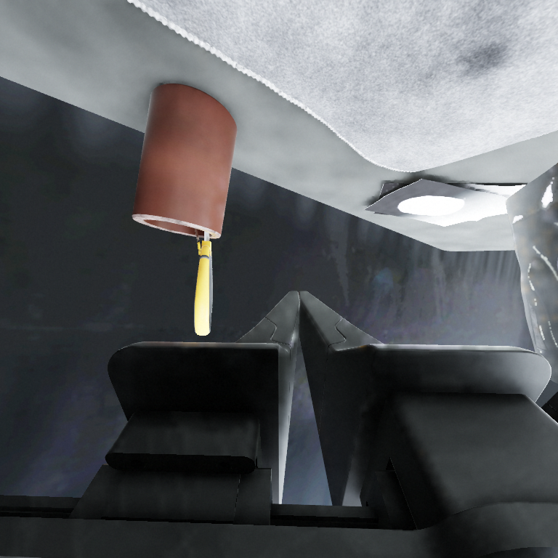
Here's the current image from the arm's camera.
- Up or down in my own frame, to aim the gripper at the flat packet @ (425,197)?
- up
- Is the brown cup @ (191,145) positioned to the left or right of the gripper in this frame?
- left
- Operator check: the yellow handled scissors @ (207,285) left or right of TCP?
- left
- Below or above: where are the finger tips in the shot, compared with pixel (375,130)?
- below
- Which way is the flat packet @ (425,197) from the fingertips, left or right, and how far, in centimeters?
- right 18.1 centimeters
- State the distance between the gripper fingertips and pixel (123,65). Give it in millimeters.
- around 234 millimeters
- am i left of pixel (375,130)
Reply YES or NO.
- YES
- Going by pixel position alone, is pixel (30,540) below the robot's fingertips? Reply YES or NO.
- YES
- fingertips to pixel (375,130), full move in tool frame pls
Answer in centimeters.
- right 7.4 centimeters, up 9.5 centimeters, forward 14.2 centimeters
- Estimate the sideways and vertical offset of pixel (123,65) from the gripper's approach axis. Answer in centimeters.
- left 13.6 centimeters, up 13.8 centimeters
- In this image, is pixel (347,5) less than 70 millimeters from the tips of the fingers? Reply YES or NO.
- NO
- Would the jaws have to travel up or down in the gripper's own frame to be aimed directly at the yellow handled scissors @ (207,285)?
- down
